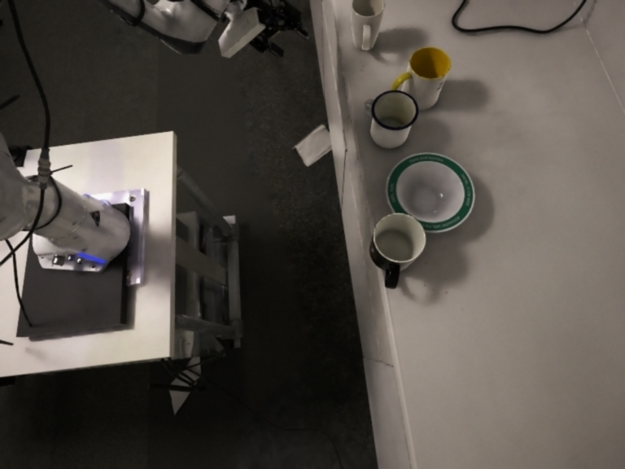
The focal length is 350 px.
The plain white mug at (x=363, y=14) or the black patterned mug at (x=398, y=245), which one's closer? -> the black patterned mug
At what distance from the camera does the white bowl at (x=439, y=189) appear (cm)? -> ~72 cm
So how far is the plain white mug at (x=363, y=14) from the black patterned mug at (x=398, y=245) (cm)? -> ~55 cm
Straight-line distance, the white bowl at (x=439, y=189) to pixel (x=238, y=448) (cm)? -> ~129 cm
